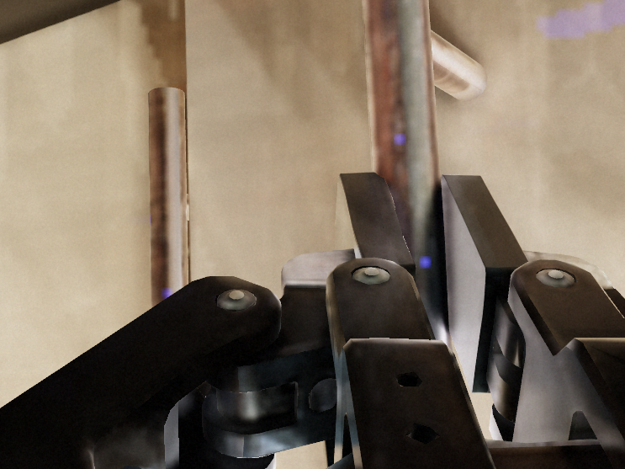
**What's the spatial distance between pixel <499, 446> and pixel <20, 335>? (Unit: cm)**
Measured in 3D, the distance from pixel <499, 446> to pixel <20, 335> is 31.3 cm.

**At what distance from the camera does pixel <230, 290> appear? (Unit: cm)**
The depth at pixel <230, 290> is 12.2 cm.

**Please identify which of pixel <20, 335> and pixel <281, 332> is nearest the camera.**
Of pixel <20, 335> and pixel <281, 332>, the lower depth value goes to pixel <281, 332>.

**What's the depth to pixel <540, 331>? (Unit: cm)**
The z-distance from the camera to pixel <540, 331> is 11.7 cm.

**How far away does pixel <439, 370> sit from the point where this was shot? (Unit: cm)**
The estimated depth of pixel <439, 370> from the camera is 10.0 cm.

